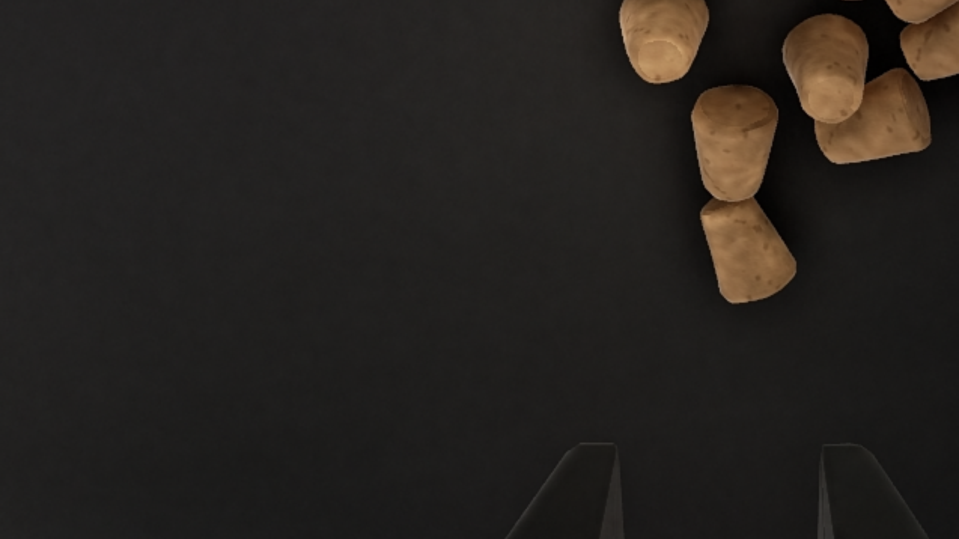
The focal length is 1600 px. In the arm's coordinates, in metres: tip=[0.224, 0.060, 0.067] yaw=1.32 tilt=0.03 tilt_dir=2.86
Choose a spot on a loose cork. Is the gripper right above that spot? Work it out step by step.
Loose cork: pixel (745, 267)
Where the gripper would land: (722, 180)
Error right in the picture ≈ 0.002 m
Error up in the picture ≈ -0.009 m
Picture right, in the arm's axes = (cos(yaw), sin(yaw)) = (cos(1.32), sin(1.32)) = (0.248, 0.969)
Picture up, in the arm's axes = (-sin(yaw), cos(yaw)) = (-0.969, 0.248)
Move = error right · picture right + error up · picture up = 0.002 · (0.248, 0.969) + (-0.009) · (-0.969, 0.248) = (0.009, 0.000) m
Goal = tip + move = (0.224, 0.060) + (0.009, 0.000) = (0.233, 0.060) m
Length of the move = √(0.009² + 0.000²) = 0.009 m
Lined up (within 0.02 m)? 0.009 < 0.02, so yes
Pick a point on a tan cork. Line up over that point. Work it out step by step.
Tan cork: pixel (658, 36)
Where the gripper would land: (722, 180)
Error right in the picture ≈ -0.005 m
Error up in the picture ≈ 0.017 m
Picture right, in the arm's axes = (cos(yaw), sin(yaw)) = (cos(1.32), sin(1.32)) = (0.248, 0.969)
Picture up, in the arm's axes = (-sin(yaw), cos(yaw)) = (-0.969, 0.248)
Move = error right · picture right + error up · picture up = -0.005 · (0.248, 0.969) + 0.017 · (-0.969, 0.248) = (-0.018, -0.001) m
Goal = tip + move = (0.224, 0.060) + (-0.018, -0.001) = (0.206, 0.059) m
Length of the move = √((-0.018)² + (-0.001)²) = 0.018 m
Already lined up (within 0.02 m)? 0.018 < 0.02, so yes
